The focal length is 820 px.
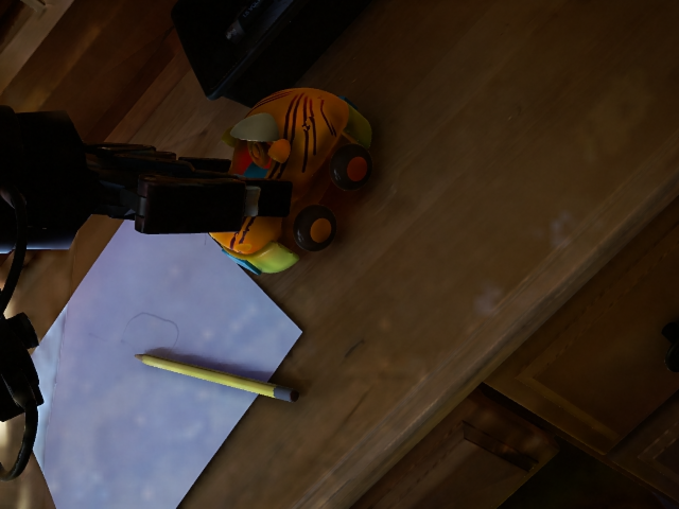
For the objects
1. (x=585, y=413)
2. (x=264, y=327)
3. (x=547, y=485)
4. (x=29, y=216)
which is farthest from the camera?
(x=547, y=485)

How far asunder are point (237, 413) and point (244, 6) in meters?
0.378

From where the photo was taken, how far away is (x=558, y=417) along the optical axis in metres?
0.477

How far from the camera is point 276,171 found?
1.594 ft

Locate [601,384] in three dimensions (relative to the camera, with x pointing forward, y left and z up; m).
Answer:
(0.462, -0.148, -0.073)

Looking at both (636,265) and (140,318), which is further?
(140,318)

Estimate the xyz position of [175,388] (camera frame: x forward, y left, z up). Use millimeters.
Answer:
(543, 109, -89)

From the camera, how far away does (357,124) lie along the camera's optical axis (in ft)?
1.645

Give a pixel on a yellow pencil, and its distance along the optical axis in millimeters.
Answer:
(174, 367), 542 millimeters

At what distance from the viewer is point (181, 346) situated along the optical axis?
1.837ft

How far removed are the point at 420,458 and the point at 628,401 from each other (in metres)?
0.134

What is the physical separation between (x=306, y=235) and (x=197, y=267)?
13.7 cm

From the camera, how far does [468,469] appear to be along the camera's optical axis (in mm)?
459

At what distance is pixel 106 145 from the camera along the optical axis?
1.675 feet

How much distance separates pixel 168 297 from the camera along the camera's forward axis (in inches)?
23.60

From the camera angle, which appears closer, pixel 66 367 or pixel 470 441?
pixel 470 441

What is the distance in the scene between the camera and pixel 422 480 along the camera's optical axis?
0.449 metres

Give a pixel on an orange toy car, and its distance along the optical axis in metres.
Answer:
(297,134), 0.481 metres

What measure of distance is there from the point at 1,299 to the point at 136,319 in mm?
272
